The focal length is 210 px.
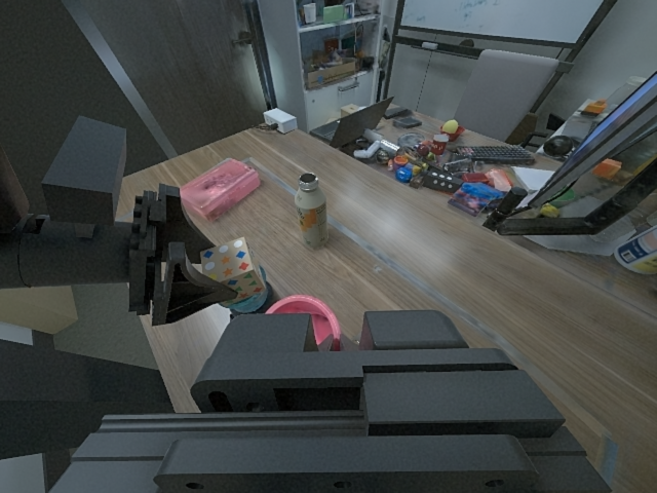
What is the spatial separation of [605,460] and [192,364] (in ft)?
2.097

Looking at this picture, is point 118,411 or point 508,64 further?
point 508,64

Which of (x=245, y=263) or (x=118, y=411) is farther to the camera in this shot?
(x=118, y=411)

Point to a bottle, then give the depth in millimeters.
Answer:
[310, 218], 441 millimeters

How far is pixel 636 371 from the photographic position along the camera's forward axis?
355 mm

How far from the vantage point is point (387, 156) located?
0.917 metres

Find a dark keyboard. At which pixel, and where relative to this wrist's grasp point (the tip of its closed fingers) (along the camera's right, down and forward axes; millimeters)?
[480, 155], offset (665, -467, 781)

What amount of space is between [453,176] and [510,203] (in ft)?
1.066

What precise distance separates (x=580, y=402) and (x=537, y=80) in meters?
1.563

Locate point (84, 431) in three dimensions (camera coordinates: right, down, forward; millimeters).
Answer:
(-630, 479, 550)

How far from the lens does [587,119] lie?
3.918 feet

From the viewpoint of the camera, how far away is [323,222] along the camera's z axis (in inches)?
18.50

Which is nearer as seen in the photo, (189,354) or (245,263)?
(245,263)

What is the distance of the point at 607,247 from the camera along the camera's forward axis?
653mm

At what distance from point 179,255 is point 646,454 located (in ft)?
2.107

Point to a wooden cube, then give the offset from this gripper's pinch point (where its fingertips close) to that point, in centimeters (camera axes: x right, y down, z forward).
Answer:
[243, 267], offset (-10.7, -4.2, 9.9)

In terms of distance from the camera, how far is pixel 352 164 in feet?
2.419

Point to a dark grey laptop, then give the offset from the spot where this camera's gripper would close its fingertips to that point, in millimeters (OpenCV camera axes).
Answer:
(352, 131), offset (105, -590, 817)

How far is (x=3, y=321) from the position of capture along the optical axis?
3.577ft

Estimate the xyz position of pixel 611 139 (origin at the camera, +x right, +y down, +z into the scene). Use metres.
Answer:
(0.562, -0.213, 0.423)

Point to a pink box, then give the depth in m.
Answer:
[218,195], 0.573 m

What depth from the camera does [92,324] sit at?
51.80 inches
